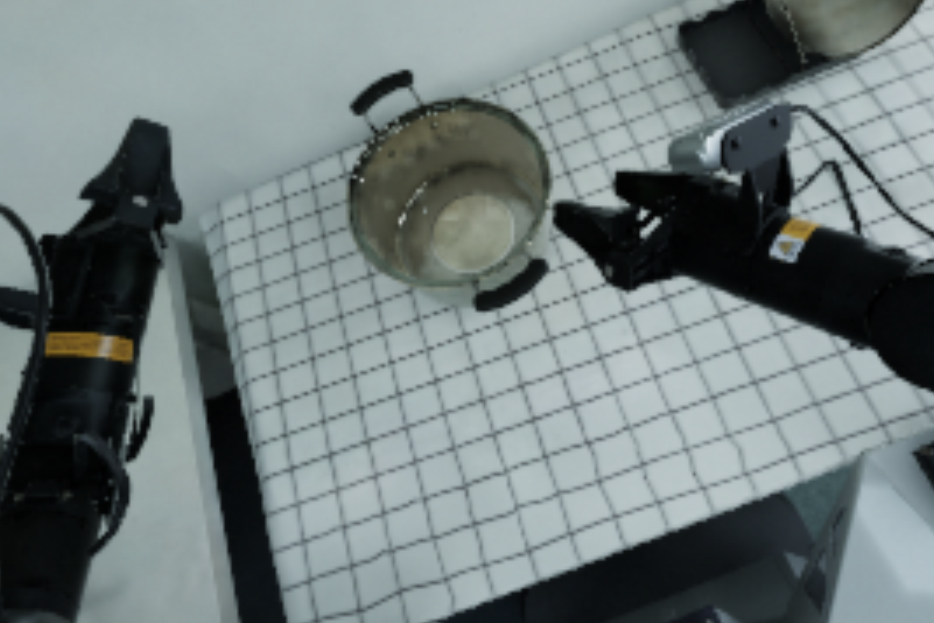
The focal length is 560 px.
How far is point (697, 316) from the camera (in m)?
0.64
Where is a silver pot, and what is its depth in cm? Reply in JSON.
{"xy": [508, 176], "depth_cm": 73.9}
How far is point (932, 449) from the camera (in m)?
0.52
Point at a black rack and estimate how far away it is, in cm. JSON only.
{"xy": [736, 68], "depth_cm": 73.7}
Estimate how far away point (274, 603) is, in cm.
130.2
